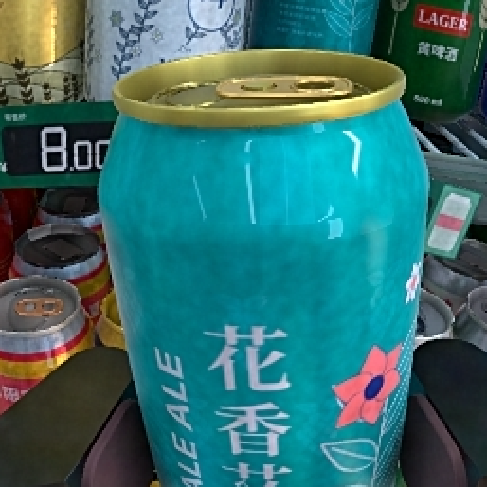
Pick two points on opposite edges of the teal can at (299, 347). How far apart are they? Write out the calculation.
Actual size ≈ 5.7 cm
Opposite edges: (126, 347), (413, 347)
Size in the image = 413 - 126 = 287 px
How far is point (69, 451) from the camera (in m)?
0.120
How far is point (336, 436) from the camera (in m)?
0.115
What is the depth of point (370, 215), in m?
0.095
